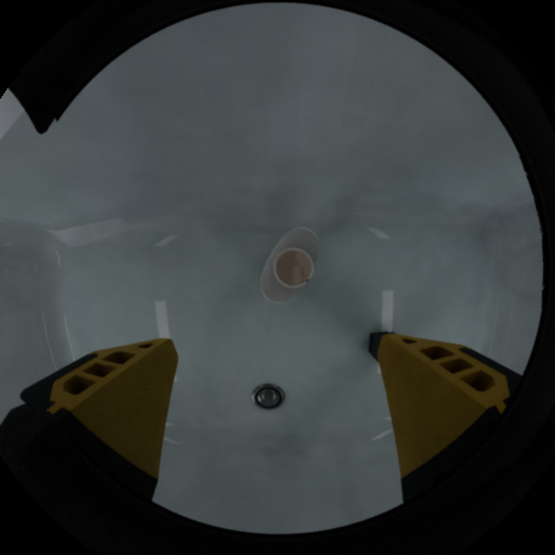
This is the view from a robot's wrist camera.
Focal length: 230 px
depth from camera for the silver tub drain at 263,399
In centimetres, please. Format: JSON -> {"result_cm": 39.7}
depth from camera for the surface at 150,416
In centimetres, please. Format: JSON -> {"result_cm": 6.7}
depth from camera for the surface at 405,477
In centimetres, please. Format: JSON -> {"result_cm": 5.4}
